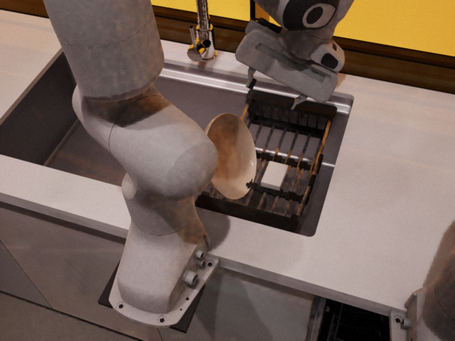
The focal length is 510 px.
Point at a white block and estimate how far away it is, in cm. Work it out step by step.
Position in the image: (278, 172)
Edges: (264, 171), (284, 179)
Size in pixels = sqrt((284 - 264)^2 + (179 - 171)^2) = 22 px
Physical size: about 4.8 cm
Depth = focal length * physical size / size in pixels = 510 * 4.8 / 22 = 111.3 cm
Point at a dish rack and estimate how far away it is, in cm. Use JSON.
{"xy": [268, 218], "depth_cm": 102.0}
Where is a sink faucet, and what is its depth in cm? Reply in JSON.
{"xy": [205, 50], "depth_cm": 123.6}
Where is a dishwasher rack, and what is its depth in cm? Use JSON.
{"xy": [336, 306], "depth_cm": 105.6}
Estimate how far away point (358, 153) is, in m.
1.084
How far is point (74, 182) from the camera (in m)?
1.074
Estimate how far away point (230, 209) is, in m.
1.039
